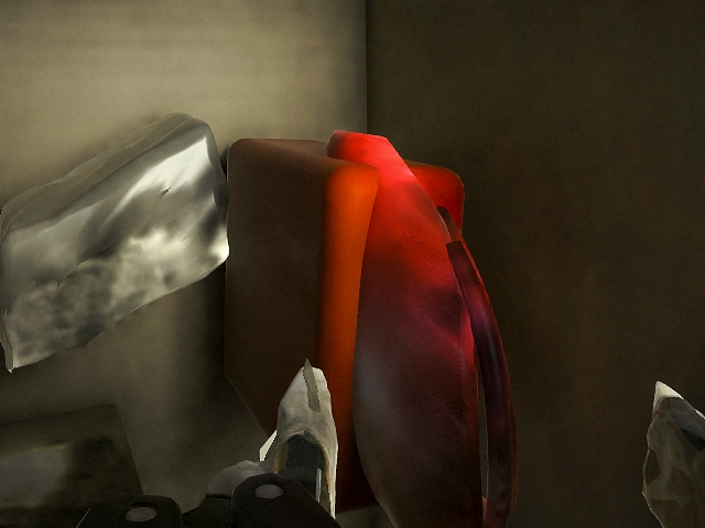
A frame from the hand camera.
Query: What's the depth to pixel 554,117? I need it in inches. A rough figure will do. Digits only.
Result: 8
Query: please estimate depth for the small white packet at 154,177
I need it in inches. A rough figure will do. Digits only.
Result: 9
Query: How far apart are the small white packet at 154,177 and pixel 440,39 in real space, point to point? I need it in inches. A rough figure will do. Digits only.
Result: 5
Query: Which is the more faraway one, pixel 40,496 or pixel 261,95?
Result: pixel 261,95
